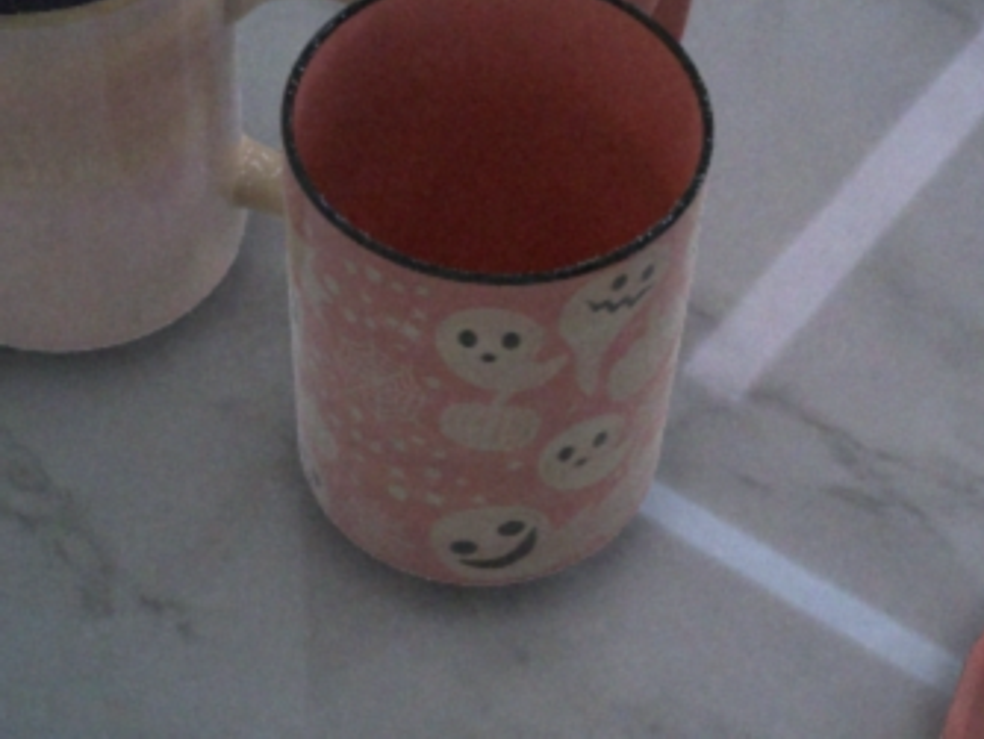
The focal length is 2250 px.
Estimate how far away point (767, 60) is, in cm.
64.4
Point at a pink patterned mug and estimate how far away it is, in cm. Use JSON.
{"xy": [490, 195], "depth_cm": 53.5}
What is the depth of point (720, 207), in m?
0.607
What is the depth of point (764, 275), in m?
0.594
